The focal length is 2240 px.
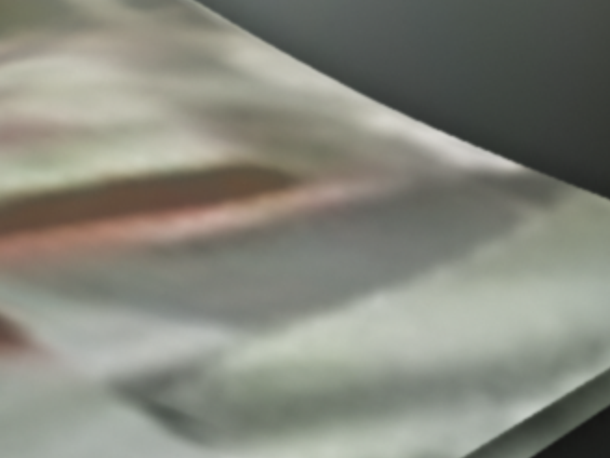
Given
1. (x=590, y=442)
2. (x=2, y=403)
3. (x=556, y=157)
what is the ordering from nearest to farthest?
(x=2, y=403) → (x=590, y=442) → (x=556, y=157)

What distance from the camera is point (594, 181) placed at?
48.2 cm

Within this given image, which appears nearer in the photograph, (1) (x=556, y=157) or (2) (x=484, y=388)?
(2) (x=484, y=388)

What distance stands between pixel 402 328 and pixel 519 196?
1.87 inches

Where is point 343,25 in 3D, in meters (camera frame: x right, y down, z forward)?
(0.009, -0.046, 0.511)

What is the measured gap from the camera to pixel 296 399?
0.418m

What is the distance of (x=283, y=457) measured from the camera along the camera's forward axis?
0.408 m

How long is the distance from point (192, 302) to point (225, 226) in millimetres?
22

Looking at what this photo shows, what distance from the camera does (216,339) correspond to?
42.5 centimetres

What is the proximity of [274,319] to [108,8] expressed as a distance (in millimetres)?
93

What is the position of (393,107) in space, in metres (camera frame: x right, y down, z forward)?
(0.019, -0.027, 0.494)

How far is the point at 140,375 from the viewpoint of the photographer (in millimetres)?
416

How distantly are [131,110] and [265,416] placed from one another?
78 mm

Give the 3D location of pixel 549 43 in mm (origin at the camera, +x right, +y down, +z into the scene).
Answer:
(56, -42, 511)

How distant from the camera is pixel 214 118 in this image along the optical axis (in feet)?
1.518

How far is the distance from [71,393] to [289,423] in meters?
0.040

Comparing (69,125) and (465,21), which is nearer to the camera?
(69,125)

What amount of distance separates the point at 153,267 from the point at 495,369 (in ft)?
0.226

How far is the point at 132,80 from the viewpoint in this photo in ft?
1.528

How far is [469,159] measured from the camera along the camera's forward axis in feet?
1.546

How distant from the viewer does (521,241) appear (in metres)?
0.456

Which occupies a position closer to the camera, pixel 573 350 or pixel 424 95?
pixel 573 350

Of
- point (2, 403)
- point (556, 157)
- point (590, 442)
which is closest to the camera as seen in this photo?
point (2, 403)
